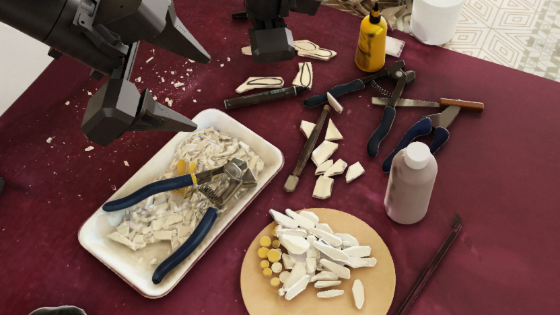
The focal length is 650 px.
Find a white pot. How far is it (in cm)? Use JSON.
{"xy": [433, 1], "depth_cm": 102.4}
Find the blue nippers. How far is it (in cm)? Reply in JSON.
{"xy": [211, 214], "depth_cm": 88.6}
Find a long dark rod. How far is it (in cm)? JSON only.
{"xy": [434, 263], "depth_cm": 88.8}
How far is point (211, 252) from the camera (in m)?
0.89
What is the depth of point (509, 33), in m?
1.12
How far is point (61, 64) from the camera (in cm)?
104.3
